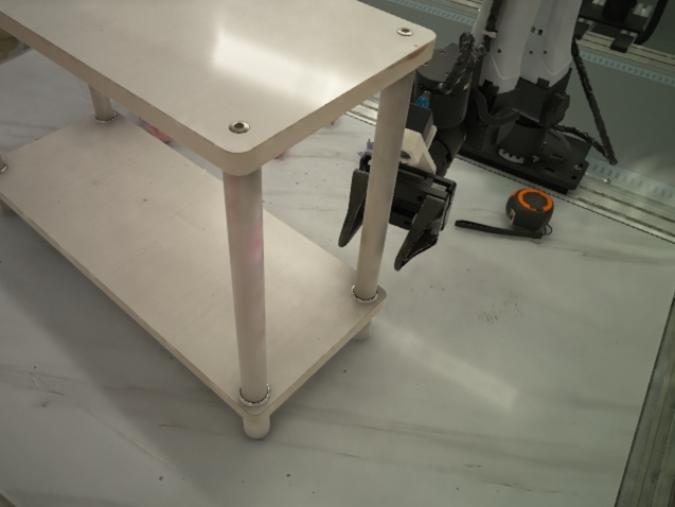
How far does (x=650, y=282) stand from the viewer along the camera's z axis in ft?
2.445

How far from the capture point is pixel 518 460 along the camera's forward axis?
1.867 ft

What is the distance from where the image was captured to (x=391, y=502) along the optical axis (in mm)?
533

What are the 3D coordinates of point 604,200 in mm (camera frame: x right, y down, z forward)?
(382, -75, 854)

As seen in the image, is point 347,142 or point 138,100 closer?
point 138,100

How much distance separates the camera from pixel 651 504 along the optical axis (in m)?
0.600

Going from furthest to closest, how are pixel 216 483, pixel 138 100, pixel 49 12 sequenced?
pixel 216 483, pixel 49 12, pixel 138 100

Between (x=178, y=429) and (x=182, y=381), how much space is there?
2.09 inches

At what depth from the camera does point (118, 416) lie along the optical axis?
22.51 inches

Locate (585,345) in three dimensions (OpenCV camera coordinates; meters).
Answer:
(0.279, 0.103, 0.671)

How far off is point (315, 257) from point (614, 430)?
1.153 feet

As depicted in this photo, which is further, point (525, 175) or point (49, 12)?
point (525, 175)

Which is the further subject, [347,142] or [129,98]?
[347,142]

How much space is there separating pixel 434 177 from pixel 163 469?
0.378 metres

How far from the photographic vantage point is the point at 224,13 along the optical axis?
0.422m

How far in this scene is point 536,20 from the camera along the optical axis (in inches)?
27.83

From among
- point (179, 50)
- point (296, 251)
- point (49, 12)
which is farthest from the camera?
point (296, 251)

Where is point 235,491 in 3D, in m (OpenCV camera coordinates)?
(-0.092, 0.215, 0.529)

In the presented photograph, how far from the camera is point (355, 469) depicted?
0.552 metres

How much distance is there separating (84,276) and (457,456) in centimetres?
46.5

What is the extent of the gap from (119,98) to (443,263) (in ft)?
1.583

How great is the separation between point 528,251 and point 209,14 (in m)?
0.515

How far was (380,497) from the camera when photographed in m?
0.535
